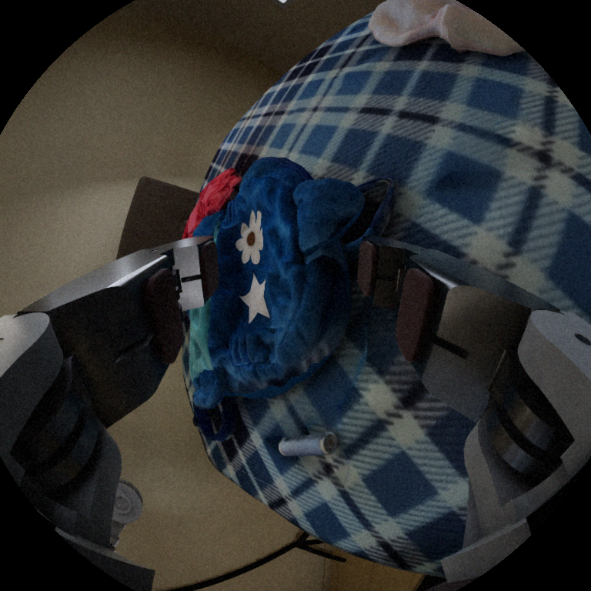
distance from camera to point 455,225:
13.0 centimeters
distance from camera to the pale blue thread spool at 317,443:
16.7 centimeters
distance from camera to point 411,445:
12.9 centimeters
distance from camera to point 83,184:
52.3 centimeters
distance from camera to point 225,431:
28.8 centimeters
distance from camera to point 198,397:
26.3 centimeters
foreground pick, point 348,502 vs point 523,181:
point 523,181
